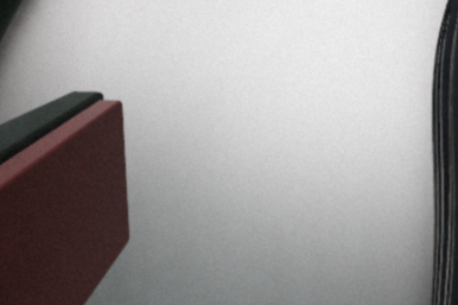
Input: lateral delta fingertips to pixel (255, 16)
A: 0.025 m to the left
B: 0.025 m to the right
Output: A: 0.025 m to the left
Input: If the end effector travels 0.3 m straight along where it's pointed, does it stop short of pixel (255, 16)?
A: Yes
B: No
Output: B: No
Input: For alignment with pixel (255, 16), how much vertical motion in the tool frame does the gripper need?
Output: 0.012 m up.
